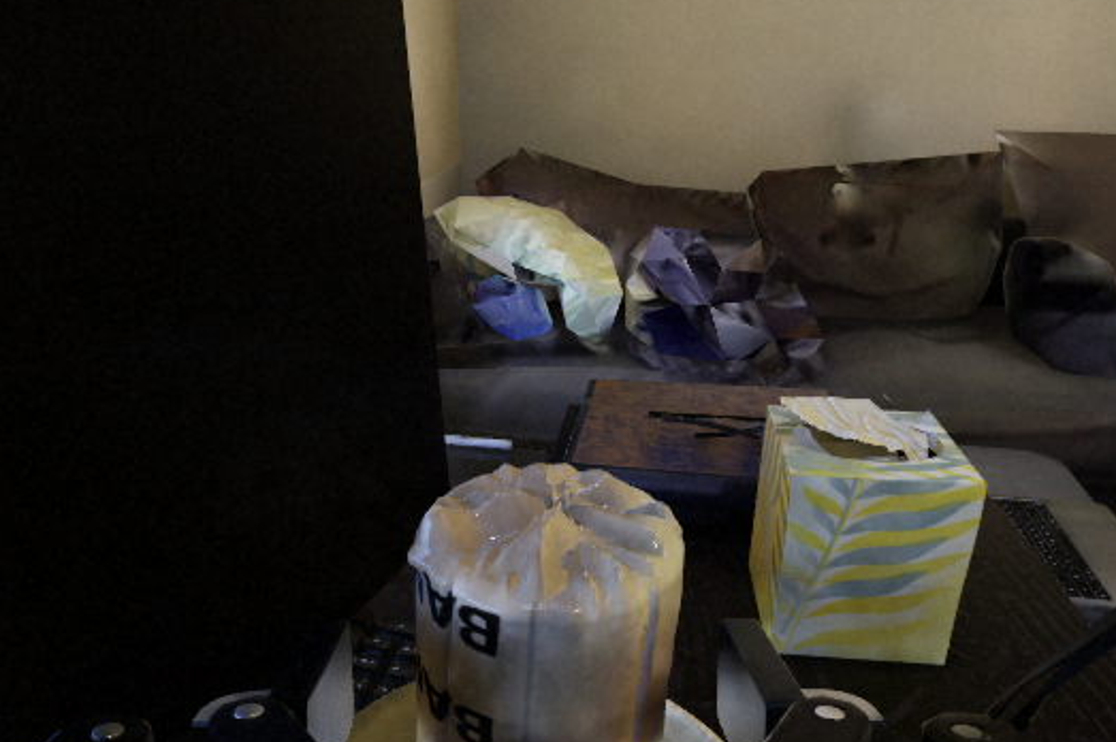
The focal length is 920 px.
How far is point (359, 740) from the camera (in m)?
0.219
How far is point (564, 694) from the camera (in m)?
0.151
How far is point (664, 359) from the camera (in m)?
1.951
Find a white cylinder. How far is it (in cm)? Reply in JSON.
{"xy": [496, 627], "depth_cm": 14.8}
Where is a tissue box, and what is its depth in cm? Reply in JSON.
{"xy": [867, 561], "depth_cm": 55.7}
